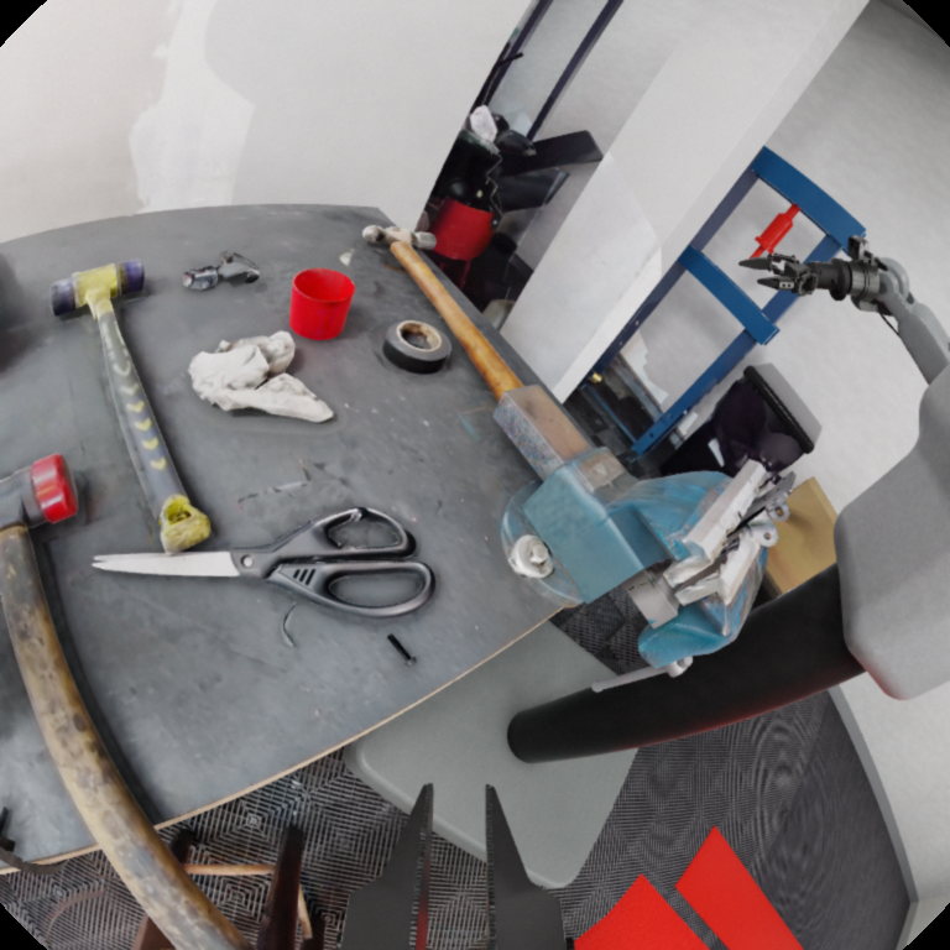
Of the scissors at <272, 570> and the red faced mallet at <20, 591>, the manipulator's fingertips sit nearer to the scissors.
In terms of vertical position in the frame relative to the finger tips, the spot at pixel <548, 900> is further down.
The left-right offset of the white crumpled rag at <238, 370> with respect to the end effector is 15.9 cm to the left.
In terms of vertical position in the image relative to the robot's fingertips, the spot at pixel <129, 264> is further up.
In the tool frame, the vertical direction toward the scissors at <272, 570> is down.
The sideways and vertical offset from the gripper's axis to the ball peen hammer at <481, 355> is 1.0 cm to the right and 7.6 cm up.
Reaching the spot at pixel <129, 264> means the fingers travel 30.5 cm to the left, 19.0 cm up and 26.2 cm forward.
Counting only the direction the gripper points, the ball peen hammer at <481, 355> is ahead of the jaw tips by 36.0 cm.
